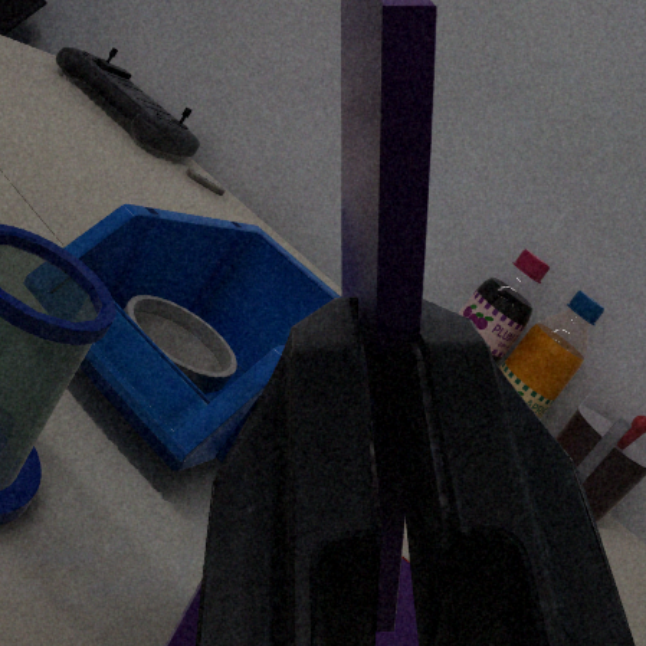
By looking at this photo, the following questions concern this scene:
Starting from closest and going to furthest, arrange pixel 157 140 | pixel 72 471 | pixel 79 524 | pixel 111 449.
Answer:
pixel 79 524
pixel 72 471
pixel 111 449
pixel 157 140

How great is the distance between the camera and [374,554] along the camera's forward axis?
0.197ft

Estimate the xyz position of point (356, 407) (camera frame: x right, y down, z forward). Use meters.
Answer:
(0.003, 0.008, 0.070)

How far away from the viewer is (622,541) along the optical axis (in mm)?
631

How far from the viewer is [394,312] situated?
0.258 feet

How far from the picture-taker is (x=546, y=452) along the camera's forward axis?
0.240ft

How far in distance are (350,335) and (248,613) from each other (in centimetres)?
3.5

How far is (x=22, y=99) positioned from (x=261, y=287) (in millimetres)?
374

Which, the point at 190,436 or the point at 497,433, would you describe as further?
the point at 190,436

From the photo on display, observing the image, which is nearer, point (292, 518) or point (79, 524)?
point (292, 518)

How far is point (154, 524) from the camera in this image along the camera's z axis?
296 millimetres

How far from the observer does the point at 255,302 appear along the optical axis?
0.47 meters

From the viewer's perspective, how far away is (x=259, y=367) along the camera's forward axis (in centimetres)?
31.9

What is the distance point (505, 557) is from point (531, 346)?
62.2 cm

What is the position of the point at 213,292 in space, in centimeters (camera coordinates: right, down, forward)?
(-7.1, -1.9, 47.5)

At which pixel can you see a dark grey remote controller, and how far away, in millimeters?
[115,88], 806 millimeters

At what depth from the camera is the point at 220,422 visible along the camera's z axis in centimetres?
30.7

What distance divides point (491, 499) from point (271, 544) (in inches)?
0.78
